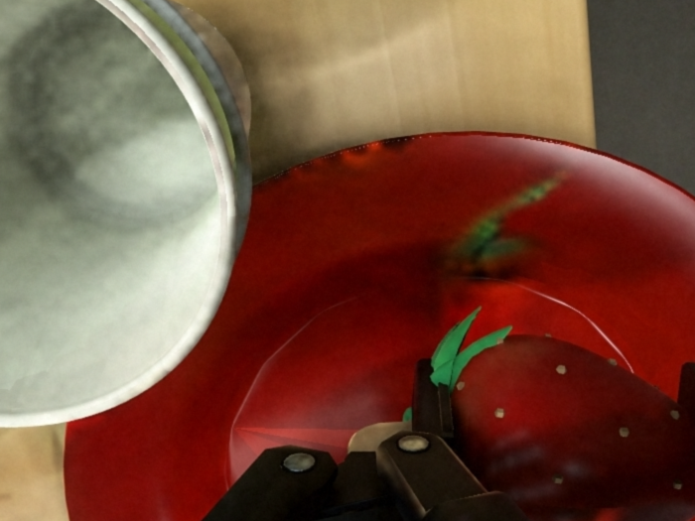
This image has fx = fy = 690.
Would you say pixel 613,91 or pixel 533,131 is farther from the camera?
pixel 613,91
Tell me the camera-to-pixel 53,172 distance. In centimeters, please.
18.7
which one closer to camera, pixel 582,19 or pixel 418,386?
pixel 418,386
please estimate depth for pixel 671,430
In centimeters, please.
12.5
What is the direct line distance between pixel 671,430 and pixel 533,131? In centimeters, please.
11.4
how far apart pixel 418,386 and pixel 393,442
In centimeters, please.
2.9
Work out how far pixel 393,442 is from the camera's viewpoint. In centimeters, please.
11.3
